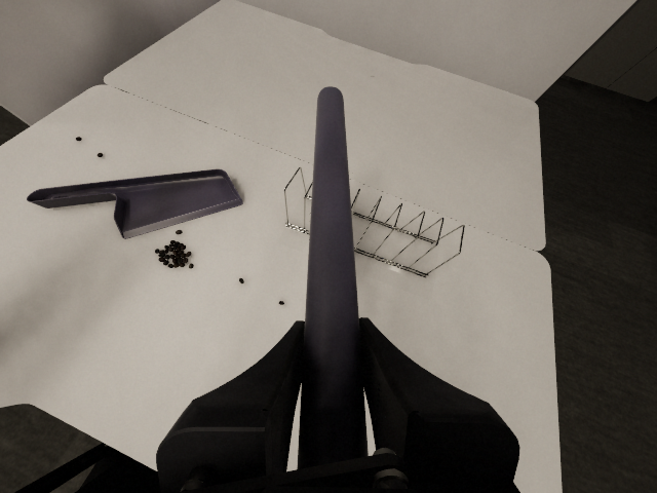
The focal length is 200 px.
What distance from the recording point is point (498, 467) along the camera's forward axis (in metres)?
0.044

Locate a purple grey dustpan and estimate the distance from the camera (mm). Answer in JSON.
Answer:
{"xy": [211, 187], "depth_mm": 421}

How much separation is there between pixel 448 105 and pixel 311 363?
2.684 ft

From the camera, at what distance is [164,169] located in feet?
1.426

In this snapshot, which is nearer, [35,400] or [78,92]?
[35,400]

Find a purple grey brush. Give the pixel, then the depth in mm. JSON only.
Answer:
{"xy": [335, 278], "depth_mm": 103}

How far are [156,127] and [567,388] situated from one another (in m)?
2.041

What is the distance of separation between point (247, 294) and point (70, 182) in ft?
1.472

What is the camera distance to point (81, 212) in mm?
382

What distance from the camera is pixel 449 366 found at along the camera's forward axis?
0.337 m

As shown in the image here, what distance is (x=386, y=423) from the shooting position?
0.062 m

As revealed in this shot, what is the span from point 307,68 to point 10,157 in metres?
0.743

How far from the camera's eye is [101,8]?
493 millimetres

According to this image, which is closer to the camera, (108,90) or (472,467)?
(472,467)

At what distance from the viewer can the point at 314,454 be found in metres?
0.072

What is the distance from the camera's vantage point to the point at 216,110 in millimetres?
517

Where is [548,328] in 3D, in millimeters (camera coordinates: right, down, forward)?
(425, 158, 377)

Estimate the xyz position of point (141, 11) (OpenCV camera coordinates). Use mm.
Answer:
(-538, -674, 561)

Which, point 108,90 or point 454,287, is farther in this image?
point 108,90
